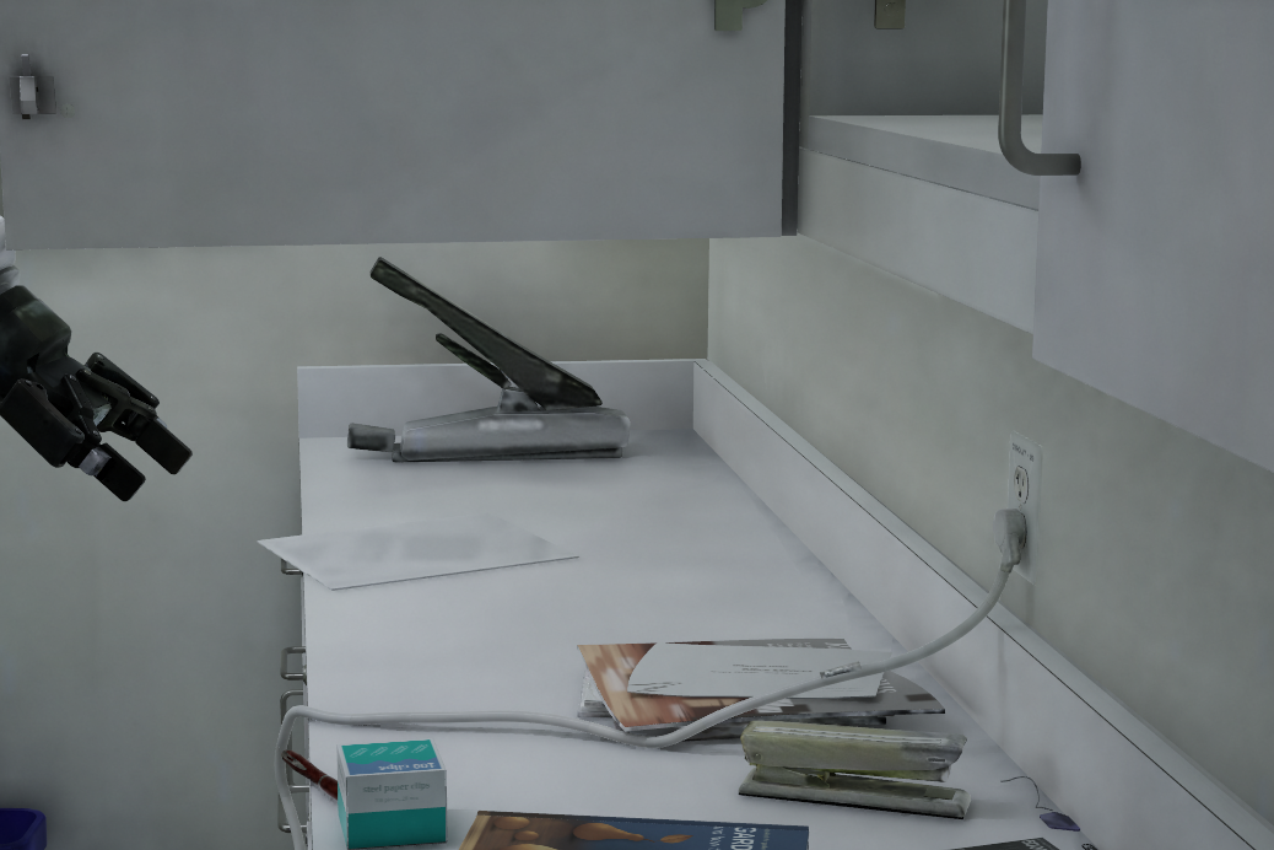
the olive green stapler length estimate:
16 centimetres
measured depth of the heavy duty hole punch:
288 centimetres
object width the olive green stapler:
6 centimetres
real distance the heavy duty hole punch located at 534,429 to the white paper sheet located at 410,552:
53 centimetres
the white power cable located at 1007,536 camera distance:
175 centimetres
